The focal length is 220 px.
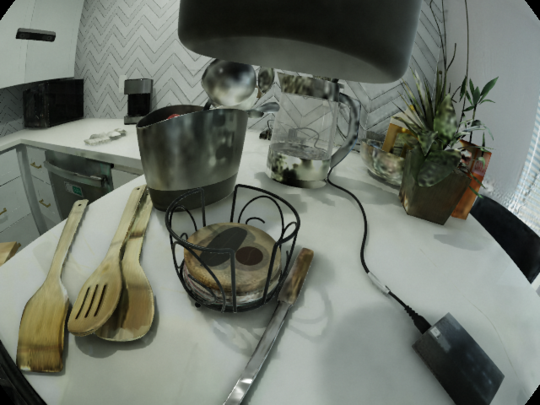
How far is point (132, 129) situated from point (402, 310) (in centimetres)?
116.3

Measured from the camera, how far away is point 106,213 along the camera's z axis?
0.971ft

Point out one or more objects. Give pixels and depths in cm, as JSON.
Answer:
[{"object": "clear glass kettle", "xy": [297, 152], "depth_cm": 46.0}, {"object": "shiny bowl", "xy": [375, 160], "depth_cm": 60.1}, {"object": "black power adapter", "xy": [458, 348], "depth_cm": 12.6}, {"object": "wooden utensils", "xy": [94, 305], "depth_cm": 14.6}, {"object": "metal ladle", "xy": [225, 87], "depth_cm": 21.4}, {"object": "metal container", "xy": [199, 137], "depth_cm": 28.8}]

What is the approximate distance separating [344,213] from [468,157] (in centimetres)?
30.0

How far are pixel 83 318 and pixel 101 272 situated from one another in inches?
2.55

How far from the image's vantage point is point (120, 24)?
925 millimetres

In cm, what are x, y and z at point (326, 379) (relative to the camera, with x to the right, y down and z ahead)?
(4.7, 14.6, 14.1)

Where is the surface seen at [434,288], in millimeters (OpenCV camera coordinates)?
(234, 122, 244)

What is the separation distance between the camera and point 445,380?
11.5cm

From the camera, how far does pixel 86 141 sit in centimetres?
62.4

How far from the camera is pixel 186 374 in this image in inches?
5.13

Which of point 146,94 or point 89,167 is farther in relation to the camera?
point 146,94

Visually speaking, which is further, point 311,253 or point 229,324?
point 311,253

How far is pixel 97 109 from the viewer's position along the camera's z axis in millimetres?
1233

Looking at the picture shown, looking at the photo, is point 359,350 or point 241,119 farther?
point 241,119

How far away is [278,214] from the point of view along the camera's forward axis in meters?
0.376

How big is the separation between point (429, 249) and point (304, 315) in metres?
0.289

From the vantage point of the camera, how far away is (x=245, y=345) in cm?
16.5
